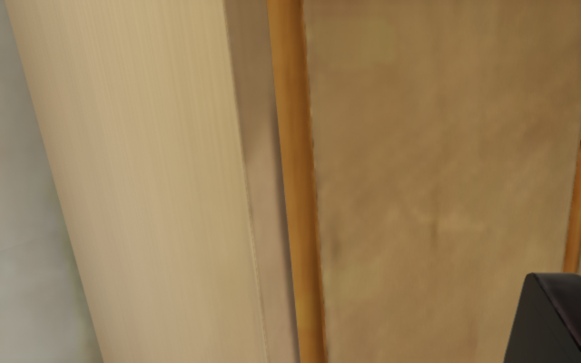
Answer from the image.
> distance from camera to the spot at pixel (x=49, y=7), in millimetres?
418 millimetres
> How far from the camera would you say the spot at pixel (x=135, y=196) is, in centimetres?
37 centimetres
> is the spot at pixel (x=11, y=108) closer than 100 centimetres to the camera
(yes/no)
Yes
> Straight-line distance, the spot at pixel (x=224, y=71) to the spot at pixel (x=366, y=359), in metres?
0.18 metres
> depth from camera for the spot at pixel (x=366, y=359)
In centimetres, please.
31 centimetres
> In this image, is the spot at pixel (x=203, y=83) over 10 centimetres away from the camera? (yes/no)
Yes
